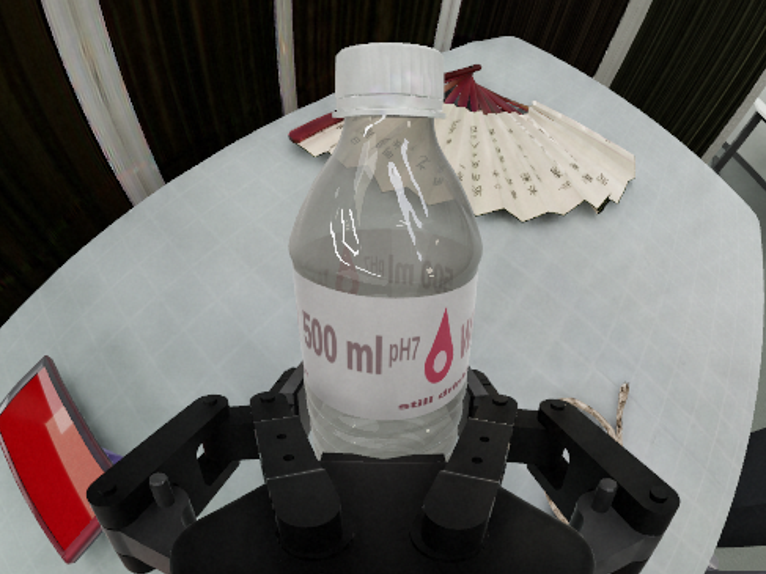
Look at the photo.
**Question:** How far forward until the jaws are level with the curled beige rope at (600, 417)?
**Answer:** 9.7 cm

**Question:** In the tool frame, what is the left/right and up/down move toward the curled beige rope at (600, 417)?
**Answer:** 18.1 cm right and 8.9 cm down

**Question:** If the end effector should aim straight at the cream folding fan at (500, 147), what in-plane move is needed?
**Answer:** 14.1 cm right and 16.1 cm up

**Question:** How far is the cream folding fan at (500, 147) in front of your fingers, counting only the direction they point?
**Answer:** 30.3 cm

